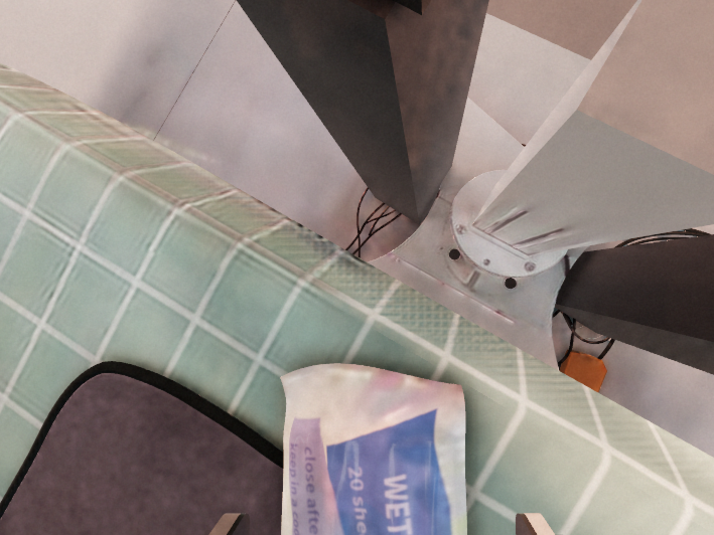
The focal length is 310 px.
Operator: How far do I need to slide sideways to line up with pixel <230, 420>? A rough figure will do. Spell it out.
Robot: Seven centimetres left.
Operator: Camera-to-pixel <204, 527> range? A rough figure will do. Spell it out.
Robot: Fifteen centimetres.
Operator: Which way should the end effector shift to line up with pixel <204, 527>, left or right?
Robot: Left.
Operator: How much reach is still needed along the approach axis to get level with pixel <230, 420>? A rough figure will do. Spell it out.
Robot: Four centimetres.
